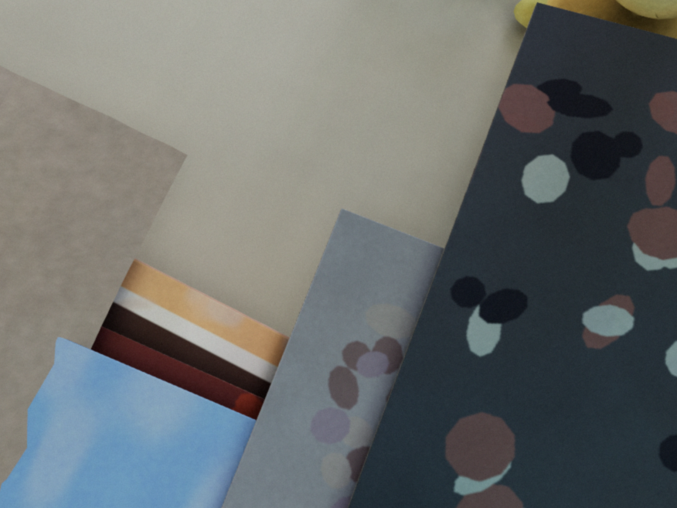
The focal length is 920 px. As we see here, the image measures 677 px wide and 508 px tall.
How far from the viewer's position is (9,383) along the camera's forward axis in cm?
19.4

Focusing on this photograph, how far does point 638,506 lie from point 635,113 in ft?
0.32

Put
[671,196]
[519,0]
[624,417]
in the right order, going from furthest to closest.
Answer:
[519,0] > [671,196] > [624,417]

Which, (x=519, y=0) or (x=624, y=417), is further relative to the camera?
(x=519, y=0)

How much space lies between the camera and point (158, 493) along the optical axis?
0.19 meters

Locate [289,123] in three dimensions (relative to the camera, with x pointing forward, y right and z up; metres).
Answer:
(0.296, -0.016, 0.042)

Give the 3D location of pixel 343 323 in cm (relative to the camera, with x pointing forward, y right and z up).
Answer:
(20.7, 0.1, -1.6)

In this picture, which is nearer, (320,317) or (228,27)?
(320,317)

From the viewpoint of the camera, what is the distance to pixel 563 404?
20.4cm

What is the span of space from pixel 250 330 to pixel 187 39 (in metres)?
0.13

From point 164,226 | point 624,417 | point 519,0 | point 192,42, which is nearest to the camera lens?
point 624,417

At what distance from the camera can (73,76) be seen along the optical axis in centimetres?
29.2

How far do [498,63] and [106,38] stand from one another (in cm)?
13.1

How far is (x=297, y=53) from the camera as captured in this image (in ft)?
1.00

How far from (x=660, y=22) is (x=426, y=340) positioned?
0.14 meters

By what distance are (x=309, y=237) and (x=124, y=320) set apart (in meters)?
0.08

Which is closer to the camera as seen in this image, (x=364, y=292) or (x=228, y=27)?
(x=364, y=292)

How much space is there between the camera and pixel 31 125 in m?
0.22

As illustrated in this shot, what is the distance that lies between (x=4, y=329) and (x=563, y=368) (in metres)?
0.12

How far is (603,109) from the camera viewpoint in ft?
0.77

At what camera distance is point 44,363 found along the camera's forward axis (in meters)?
0.20

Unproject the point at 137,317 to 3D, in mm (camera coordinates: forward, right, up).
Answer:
(212, -46, -15)

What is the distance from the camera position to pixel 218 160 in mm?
288
